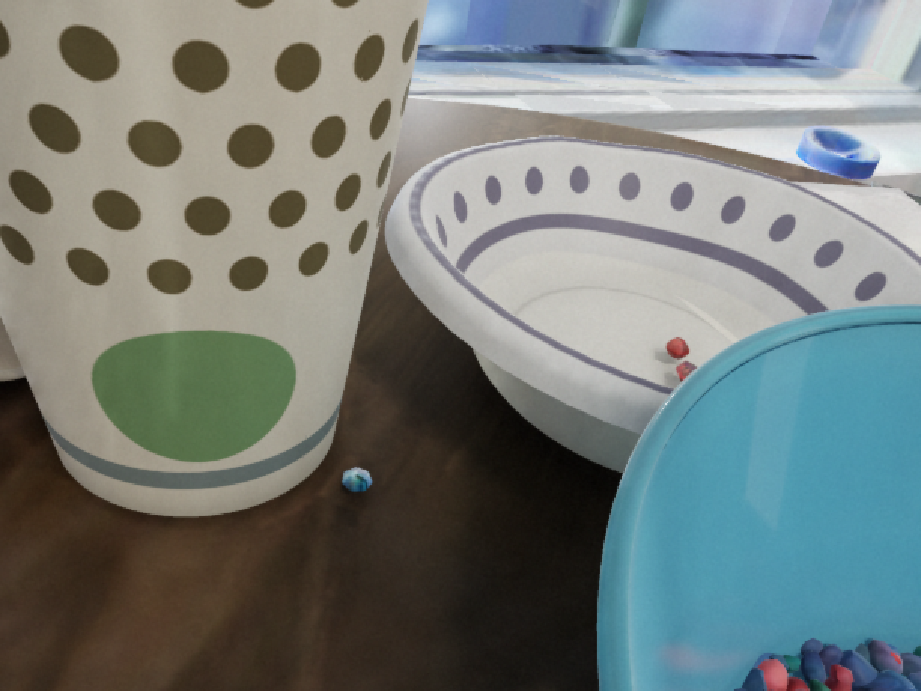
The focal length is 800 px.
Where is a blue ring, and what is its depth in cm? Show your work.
Location: (855, 152)
Endpoints: (800, 141), (878, 163)
Span in the image = sqrt((878 - 800)^2 + (163 - 141)^2) = 81 px
Actual span: about 9.4 cm
Depth = focal length * actual span / span in the image = 800 * 9.4 / 81 = 92.8 cm
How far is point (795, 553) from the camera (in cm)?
14.2
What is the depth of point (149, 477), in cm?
15.0
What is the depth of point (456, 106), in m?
0.365
